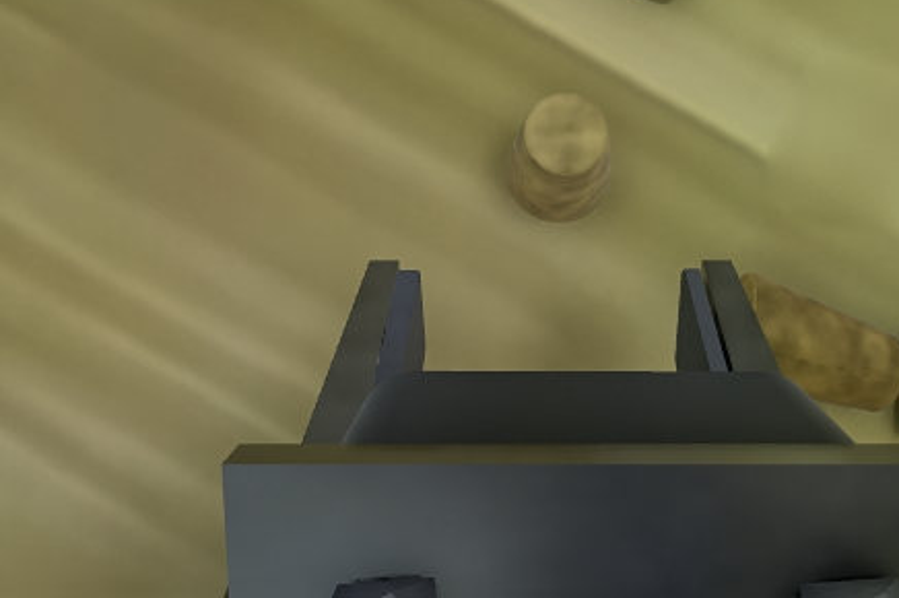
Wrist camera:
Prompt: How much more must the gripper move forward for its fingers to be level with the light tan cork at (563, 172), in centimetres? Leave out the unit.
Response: 4.0

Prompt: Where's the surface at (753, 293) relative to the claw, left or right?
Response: right

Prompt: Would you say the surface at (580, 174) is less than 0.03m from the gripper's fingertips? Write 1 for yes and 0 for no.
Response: 0

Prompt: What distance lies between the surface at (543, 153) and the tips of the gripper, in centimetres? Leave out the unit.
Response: 4.2

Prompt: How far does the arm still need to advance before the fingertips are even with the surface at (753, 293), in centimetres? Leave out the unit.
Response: 4.1

